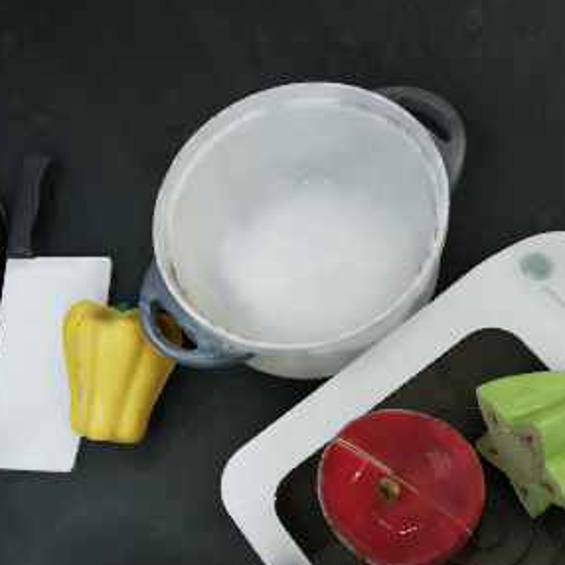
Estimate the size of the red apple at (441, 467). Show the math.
True size ≈ 4.5 cm
Edge pixels: (365, 414), (483, 496)
Apparent size = √((483 − 365)² + (496 − 414)²) = 144 px
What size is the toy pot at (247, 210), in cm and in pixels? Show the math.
True size ≈ 12.1 cm
Edge pixels: (276, 375), (326, 83)
Apparent size = √((326 − 276)² + (375 − 83)²) = 296 px
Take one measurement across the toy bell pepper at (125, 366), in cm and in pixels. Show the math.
True size ≈ 6.0 cm
Edge pixels: (123, 302), (129, 442)
Apparent size = √((129 − 123)² + (442 − 302)²) = 140 px
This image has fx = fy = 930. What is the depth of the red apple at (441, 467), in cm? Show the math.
Distance = focal length × true size ÷ apparent size = 930 × 4.5 ÷ 144 = 29.1 cm
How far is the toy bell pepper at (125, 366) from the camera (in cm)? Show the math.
Distance = focal length × true size ÷ apparent size = 930 × 6.0 ÷ 140 = 39.9 cm
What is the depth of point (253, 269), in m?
0.42
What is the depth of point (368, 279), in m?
0.41
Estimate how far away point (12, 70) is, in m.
0.50
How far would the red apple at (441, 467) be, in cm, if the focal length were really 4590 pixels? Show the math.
Distance = focal length × true size ÷ apparent size = 4590 × 4.5 ÷ 144 = 143.4 cm
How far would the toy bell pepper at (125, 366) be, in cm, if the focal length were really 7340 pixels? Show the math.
Distance = focal length × true size ÷ apparent size = 7340 × 6.0 ÷ 140 = 314.6 cm
